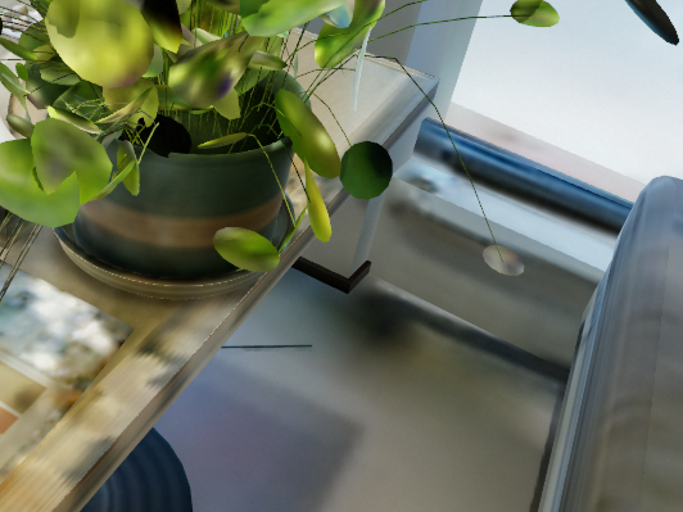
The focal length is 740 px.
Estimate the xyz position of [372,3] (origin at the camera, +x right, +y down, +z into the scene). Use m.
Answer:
(0.016, -0.134, 0.398)

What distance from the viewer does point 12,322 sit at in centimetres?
39.0

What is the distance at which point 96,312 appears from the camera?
0.408 metres

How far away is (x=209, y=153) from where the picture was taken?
389mm

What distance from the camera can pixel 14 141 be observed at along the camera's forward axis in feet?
0.810

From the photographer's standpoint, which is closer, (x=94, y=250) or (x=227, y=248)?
(x=227, y=248)

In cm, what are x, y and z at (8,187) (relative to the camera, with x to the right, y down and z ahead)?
(-10.8, -2.2, 24.0)

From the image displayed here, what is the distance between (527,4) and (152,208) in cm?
20.7

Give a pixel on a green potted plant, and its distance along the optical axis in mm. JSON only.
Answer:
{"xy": [154, 194], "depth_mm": 379}

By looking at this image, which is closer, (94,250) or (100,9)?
(100,9)

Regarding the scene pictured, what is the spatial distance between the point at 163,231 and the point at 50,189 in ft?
0.497

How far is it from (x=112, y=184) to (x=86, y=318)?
4.67 inches

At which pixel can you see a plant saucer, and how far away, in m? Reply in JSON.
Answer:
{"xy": [209, 282], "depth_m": 0.421}

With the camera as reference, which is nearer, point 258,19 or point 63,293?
point 258,19

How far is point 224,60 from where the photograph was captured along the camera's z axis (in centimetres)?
32.6

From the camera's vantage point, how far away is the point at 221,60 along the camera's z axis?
32.6 cm

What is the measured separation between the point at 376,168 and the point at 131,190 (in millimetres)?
140

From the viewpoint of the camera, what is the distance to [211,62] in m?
0.324

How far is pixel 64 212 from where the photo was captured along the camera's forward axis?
0.237 m
